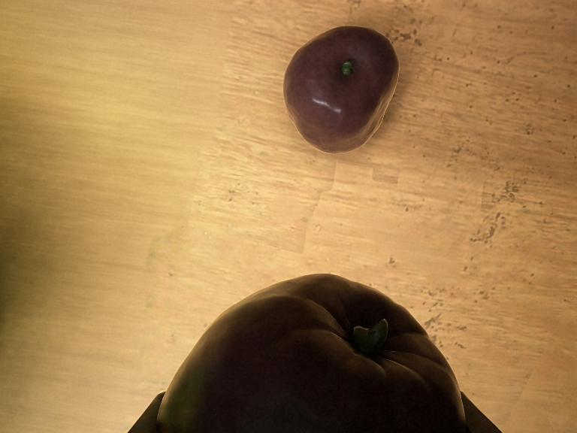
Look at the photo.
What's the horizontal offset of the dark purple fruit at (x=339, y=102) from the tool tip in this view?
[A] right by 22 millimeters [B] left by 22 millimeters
A
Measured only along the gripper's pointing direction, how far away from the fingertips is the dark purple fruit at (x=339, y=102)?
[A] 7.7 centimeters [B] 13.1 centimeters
B
